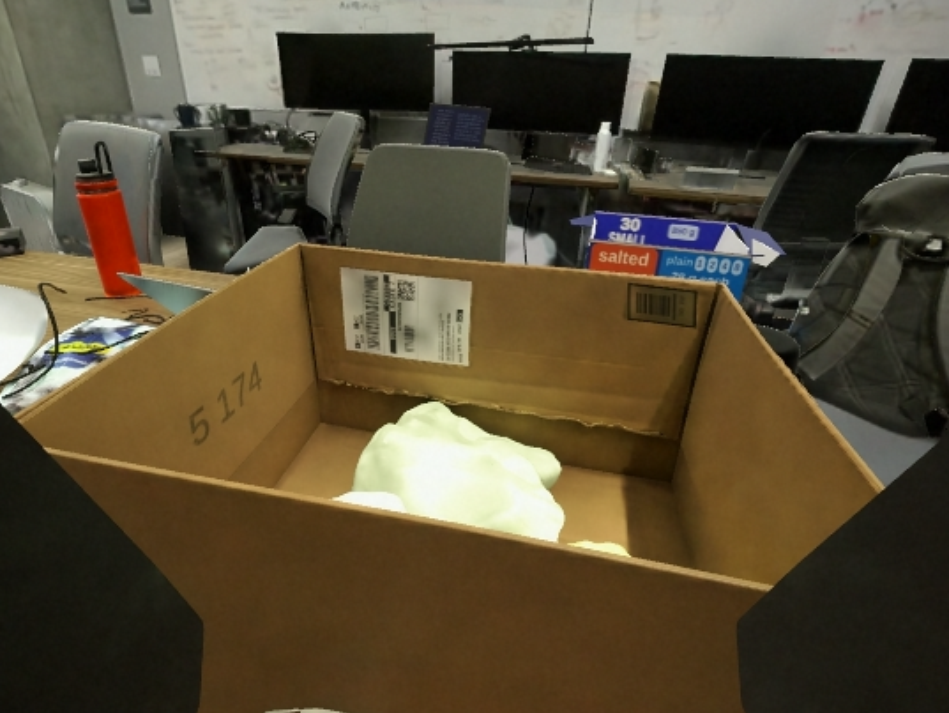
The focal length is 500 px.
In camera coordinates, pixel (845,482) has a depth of 27.1 cm.
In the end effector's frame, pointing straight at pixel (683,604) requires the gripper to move down.
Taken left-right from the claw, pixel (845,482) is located 21.3 cm to the right.
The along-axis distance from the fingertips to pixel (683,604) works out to 14.7 cm.
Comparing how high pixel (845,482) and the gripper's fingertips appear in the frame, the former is higher.
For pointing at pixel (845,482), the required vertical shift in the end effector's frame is down.
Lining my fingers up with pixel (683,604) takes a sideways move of 9.6 cm to the right.
